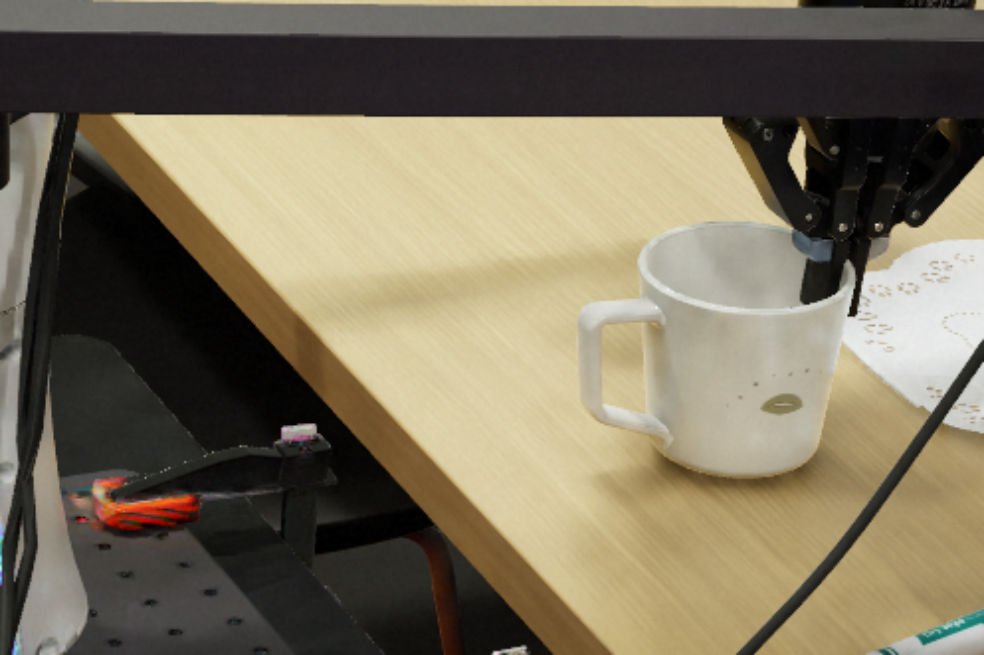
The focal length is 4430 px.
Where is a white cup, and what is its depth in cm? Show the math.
Position in the image: (755, 367)
Edge pixels: (580, 313), (835, 370)
Apparent size = sqrt((835 - 580)^2 + (370 - 313)^2) = 261 px
Physical size ≈ 11.6 cm
Distance from the camera = focal length * physical size / apparent size = 4430 * 11.6 / 261 = 196.9 cm
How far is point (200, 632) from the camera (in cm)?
174.5
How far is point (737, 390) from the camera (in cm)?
191.2
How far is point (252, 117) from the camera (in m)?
2.26
